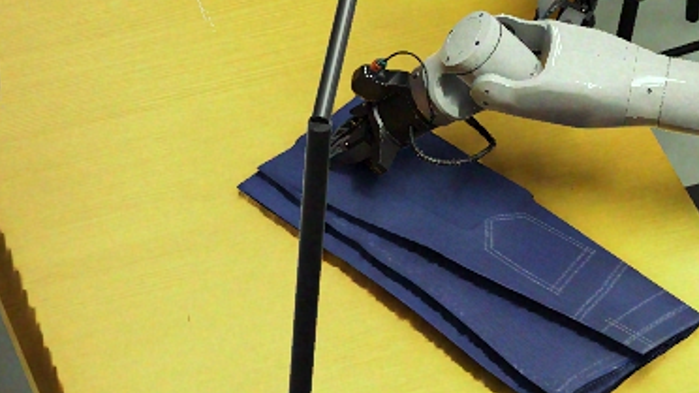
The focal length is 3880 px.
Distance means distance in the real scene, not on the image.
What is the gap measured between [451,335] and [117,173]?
459 mm

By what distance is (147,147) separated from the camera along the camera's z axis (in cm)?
452.8

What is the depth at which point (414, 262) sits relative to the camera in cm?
437.2

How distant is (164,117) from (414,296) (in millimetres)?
412

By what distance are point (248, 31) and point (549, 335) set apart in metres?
0.610

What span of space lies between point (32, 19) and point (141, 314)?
1.609 ft

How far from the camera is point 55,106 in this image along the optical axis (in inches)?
179.75

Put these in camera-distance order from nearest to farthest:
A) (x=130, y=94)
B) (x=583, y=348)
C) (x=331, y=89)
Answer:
(x=331, y=89)
(x=583, y=348)
(x=130, y=94)

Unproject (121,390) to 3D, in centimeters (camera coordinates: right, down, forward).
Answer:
(-25.1, 21.3, 427.1)

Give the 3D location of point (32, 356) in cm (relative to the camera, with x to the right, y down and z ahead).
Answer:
(-35.0, 17.7, 429.7)

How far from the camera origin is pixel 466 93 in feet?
14.439

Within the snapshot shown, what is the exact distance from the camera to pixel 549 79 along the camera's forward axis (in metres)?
4.300

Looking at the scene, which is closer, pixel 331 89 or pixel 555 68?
pixel 331 89

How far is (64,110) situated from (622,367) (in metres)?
0.749

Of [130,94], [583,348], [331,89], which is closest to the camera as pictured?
[331,89]

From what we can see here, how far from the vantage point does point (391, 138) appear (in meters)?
4.413

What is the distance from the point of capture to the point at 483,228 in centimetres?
440.7

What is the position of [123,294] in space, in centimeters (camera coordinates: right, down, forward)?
(-25.5, 11.0, 436.8)

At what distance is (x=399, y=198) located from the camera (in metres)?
4.444

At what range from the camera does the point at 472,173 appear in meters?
4.497

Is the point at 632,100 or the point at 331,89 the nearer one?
the point at 331,89

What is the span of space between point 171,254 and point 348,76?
36.1 centimetres

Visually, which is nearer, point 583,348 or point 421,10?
point 583,348
